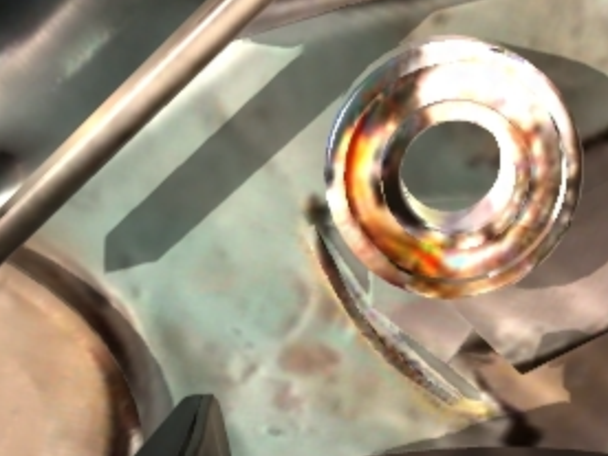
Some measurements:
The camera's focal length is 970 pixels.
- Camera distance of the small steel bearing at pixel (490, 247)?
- 12.7 cm
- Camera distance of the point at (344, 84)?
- 13.4 cm
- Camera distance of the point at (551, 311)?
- 14.2 cm
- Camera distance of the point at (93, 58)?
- 13.5 cm
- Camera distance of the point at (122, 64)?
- 13.5 cm
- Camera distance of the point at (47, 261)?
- 14.9 cm
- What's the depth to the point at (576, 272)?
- 13.9 cm
